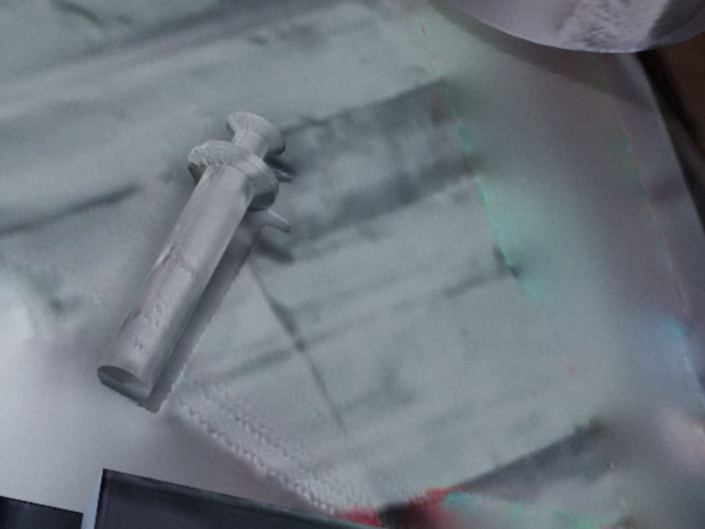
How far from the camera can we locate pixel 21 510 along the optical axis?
35.6 centimetres

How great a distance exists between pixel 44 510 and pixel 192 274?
0.387 feet

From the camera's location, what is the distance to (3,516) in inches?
13.98

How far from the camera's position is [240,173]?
481mm

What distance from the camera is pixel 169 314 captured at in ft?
1.53

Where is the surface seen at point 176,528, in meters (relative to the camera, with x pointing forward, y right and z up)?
(0.348, -0.021, -0.031)

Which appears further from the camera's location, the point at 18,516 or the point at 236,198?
the point at 236,198

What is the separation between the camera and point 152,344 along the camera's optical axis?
1.520 feet

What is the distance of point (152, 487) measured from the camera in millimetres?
349

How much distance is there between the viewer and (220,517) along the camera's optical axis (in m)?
0.35

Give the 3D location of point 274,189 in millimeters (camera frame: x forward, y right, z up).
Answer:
(482, -13, 12)

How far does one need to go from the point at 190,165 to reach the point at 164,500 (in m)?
0.14

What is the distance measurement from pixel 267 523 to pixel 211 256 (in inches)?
5.02

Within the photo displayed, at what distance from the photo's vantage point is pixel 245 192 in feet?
1.58

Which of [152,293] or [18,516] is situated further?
[152,293]
